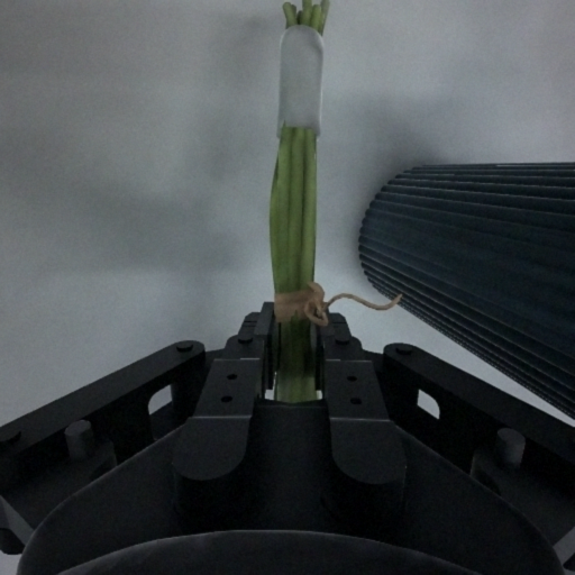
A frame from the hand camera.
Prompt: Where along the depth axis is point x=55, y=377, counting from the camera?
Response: 220 millimeters.

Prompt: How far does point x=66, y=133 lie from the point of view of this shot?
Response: 184 millimeters.

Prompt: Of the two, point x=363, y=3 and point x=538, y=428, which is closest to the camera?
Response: Point x=538, y=428.

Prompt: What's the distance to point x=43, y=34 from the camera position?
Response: 170 millimeters.

